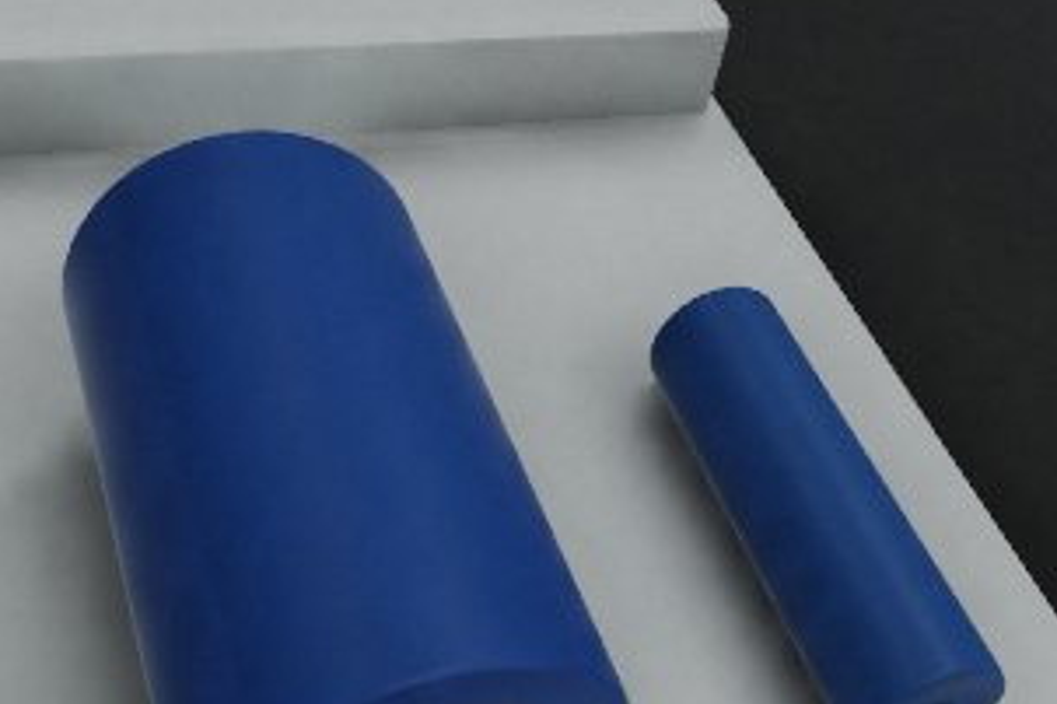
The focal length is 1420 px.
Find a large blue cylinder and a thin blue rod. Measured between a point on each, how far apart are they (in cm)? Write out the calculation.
Large blue cylinder: pixel (264, 306), depth ≈ 10.8 cm
Thin blue rod: pixel (778, 432), depth ≈ 13.5 cm
Difference in the image plane ≈ 4.4 cm
Depth difference = 13.5 − 10.8 = 2.7 cm
Distance = √(difference in the image plane² + depth difference²) = √(4.4² + 2.7²) = 5.2 cm
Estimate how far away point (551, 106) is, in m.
0.183
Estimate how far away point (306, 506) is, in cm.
9.6
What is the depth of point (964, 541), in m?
0.150
